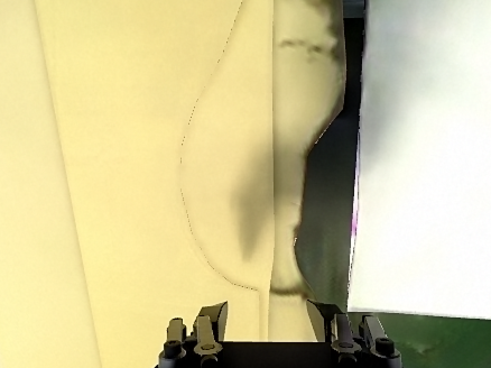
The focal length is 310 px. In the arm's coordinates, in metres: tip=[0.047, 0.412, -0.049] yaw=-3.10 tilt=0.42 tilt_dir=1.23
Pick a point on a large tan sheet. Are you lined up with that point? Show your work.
Large tan sheet: at (205, 220)
Spot straight below the gripper: (272, 274)
Error right in the picture ≈ -0.054 m
Error up in the picture ≈ 0.049 m
Picture right, in the arm's axes = (cos(yaw), sin(yaw)) = (cos(-3.10), sin(-3.10)) = (-0.999, -0.042)
Picture up, in the arm's axes = (-sin(yaw), cos(yaw)) = (0.042, -0.999)
Move = error right · picture right + error up · picture up = -0.054 · (-0.999, -0.042) + 0.049 · (0.042, -0.999) = (0.056, -0.047) m
New position = tip + move = (0.047, 0.412) + (0.056, -0.047) = (0.103, 0.365) m
Length of the move = √(0.056² + (-0.047)²) = 0.073 m
Lined up (within 0.02 m)? 0.073 ≥ 0.02, so no
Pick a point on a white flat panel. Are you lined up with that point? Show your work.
White flat panel: at (489, 89)
Spot straight below the gripper: (272, 274)
Error right in the picture ≈ 0.180 m
Error up in the picture ≈ 0.140 m
Picture right, in the arm's axes = (cos(yaw), sin(yaw)) = (cos(-3.10), sin(-3.10)) = (-0.999, -0.042)
Picture up, in the arm's axes = (-sin(yaw), cos(yaw)) = (0.042, -0.999)
Move = error right · picture right + error up · picture up = 0.180 · (-0.999, -0.042) + 0.140 · (0.042, -0.999) = (-0.174, -0.147) m
New position = tip + move = (0.047, 0.412) + (-0.174, -0.147) = (-0.127, 0.265) m
Length of the move = √((-0.174)² + (-0.147)²) = 0.228 m
Lined up (within 0.02 m)? 0.228 ≥ 0.02, so no
